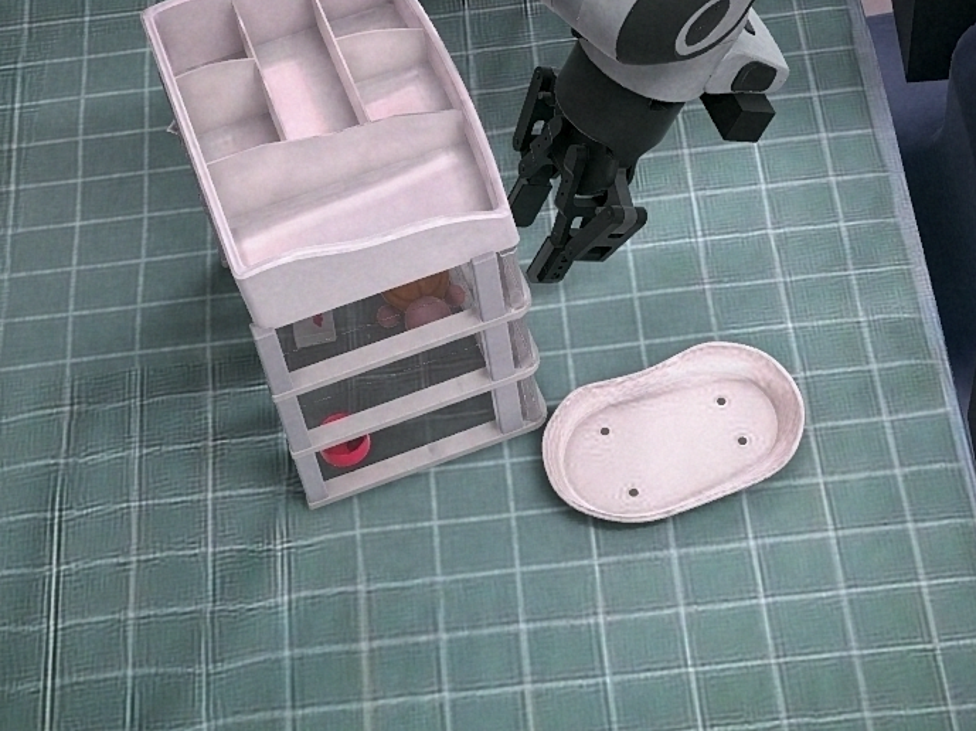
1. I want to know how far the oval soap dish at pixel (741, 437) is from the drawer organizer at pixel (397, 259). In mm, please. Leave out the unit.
279
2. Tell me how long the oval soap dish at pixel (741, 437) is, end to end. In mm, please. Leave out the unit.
165
